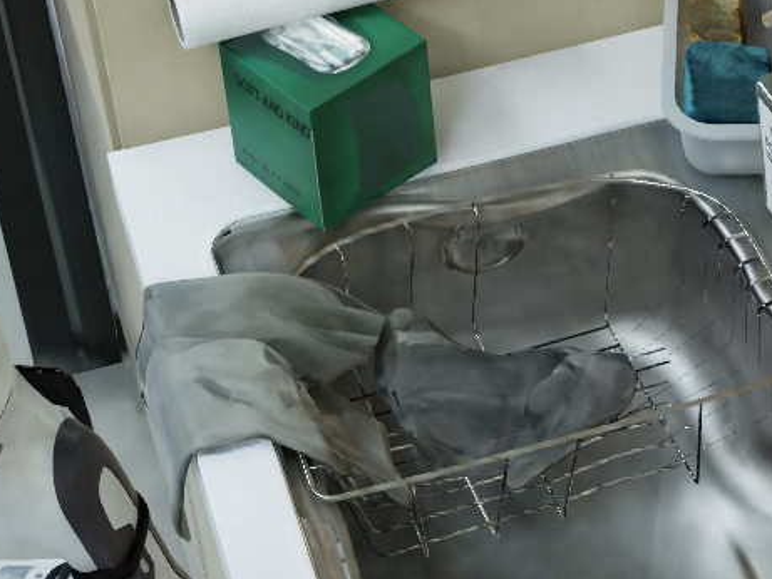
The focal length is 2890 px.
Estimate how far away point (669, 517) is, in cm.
226.0
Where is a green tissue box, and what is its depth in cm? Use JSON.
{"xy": [324, 126], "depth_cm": 220.4}
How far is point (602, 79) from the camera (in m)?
2.369
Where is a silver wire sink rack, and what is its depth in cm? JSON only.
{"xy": [396, 484], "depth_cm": 206.3}
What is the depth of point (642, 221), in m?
2.328
